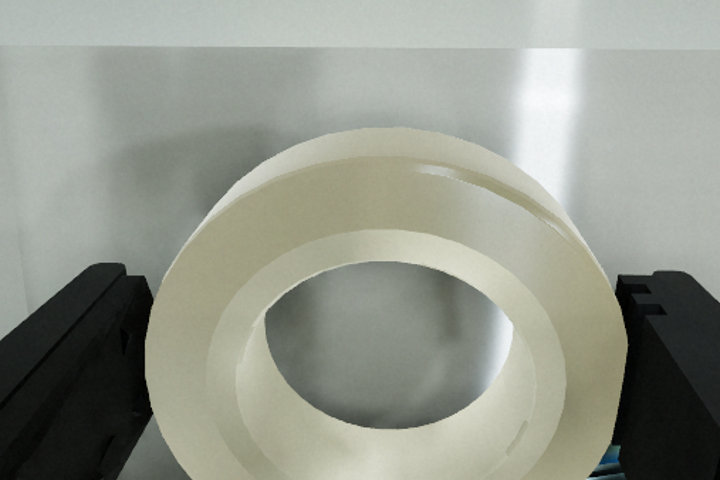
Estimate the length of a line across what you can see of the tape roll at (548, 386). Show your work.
Real size ~ 4.3 cm
Edge pixels: (149, 319), (623, 319)
Size in the image = 623 - 149 = 474 px
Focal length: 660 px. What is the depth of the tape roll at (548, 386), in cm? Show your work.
Depth = focal length * real size / size in the image = 660 * 4.3 / 474 = 6.0 cm
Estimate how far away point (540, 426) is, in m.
0.065
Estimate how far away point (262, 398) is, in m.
0.071
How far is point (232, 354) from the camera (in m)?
0.062
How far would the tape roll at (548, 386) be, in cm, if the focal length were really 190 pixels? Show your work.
Depth = focal length * real size / size in the image = 190 * 4.3 / 474 = 1.7 cm
